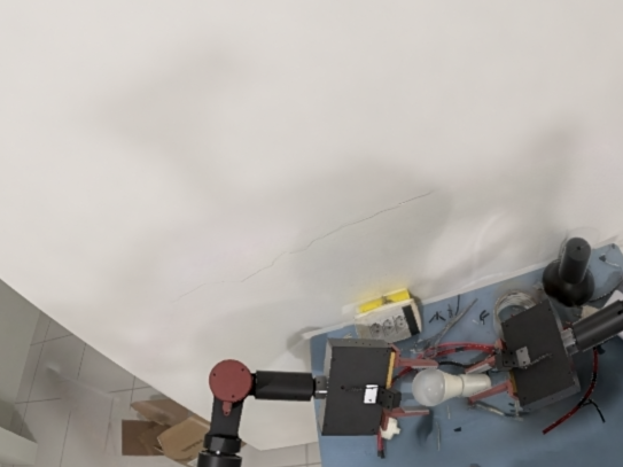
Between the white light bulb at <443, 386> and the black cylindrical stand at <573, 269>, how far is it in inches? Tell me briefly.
About 13.1 inches apart.
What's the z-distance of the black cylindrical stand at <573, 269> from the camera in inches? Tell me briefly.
26.3 inches from the camera.
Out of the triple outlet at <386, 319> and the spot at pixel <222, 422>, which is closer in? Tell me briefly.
The spot at pixel <222, 422>, by the look of it.
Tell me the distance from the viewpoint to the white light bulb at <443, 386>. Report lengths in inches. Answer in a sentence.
It's roughly 23.0 inches from the lens.
